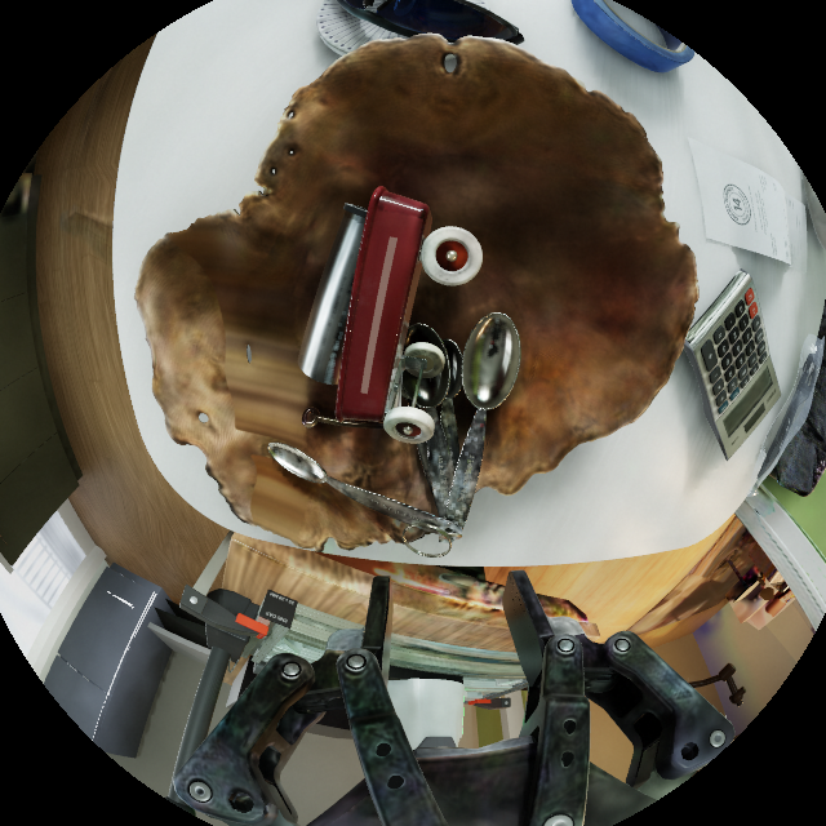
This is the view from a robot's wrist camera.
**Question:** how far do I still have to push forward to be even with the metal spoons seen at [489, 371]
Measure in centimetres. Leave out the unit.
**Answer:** 7.2

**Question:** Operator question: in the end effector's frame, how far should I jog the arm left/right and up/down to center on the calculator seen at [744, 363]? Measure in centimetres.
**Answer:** 26.9 right / 10.2 up

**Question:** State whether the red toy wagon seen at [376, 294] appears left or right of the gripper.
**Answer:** left

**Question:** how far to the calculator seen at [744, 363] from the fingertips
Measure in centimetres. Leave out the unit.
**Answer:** 29.6

